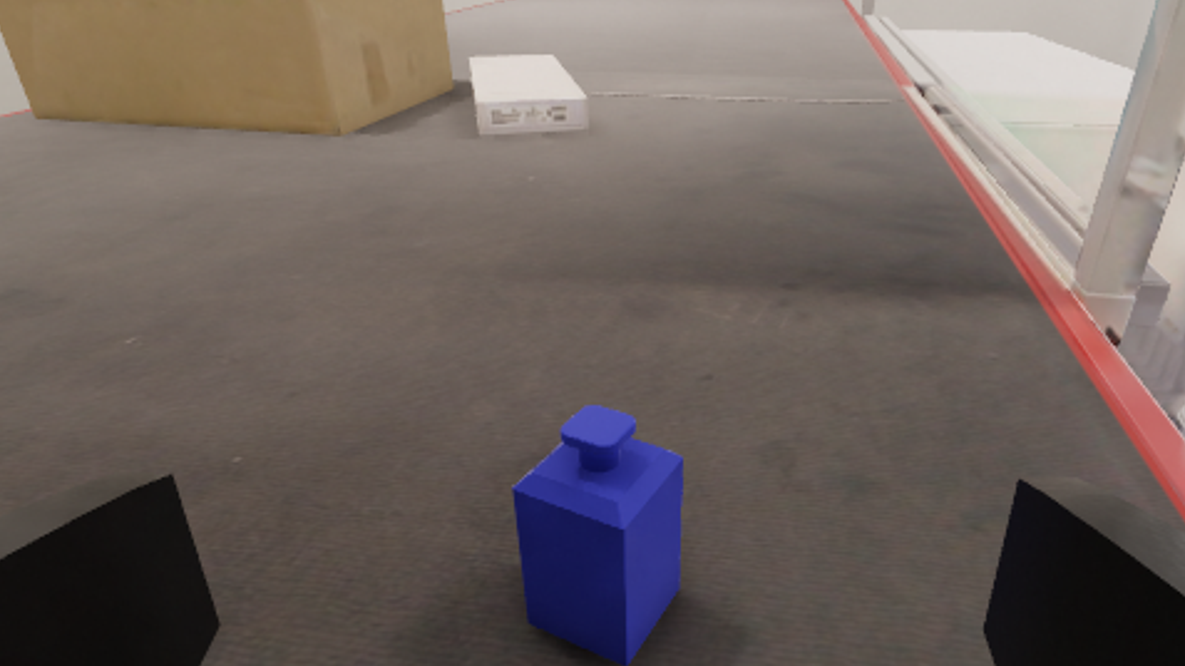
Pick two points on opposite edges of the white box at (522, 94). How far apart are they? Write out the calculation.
Actual size ≈ 14.5 cm
Edges: (475, 97), (581, 91)
Apparent size = √((581 - 475)² + (97 - 91)²) = 106 px
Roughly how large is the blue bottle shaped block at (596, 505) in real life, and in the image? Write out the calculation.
Actual size ≈ 9.5 cm
Edges: (592, 650), (600, 405)
Apparent size = √((600 - 592)² + (650 - 405)²) = 245 px
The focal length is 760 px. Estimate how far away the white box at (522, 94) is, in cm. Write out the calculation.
Distance from the camera = focal length · actual size / apparent size = 760 · 14.5 / 106 = 104.0 cm
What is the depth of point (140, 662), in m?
0.073
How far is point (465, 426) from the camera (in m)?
0.425
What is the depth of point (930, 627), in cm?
30.4
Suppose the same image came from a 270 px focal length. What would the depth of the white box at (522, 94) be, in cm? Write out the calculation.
Distance from the camera = focal length · actual size / apparent size = 270 · 14.5 / 106 = 36.9 cm
